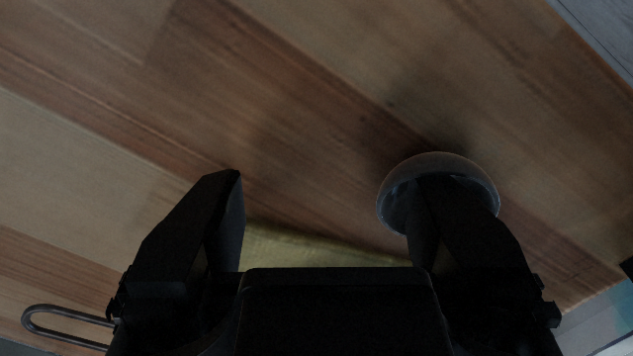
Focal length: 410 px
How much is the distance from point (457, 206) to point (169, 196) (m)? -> Estimated: 0.097m.
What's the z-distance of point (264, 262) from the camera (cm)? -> 15.5cm from the camera.
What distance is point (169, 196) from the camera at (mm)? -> It's about 144mm away.
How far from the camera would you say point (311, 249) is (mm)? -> That's 152mm.
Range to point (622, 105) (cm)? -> Looks like 12.3cm.
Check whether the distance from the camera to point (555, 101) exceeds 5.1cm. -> yes
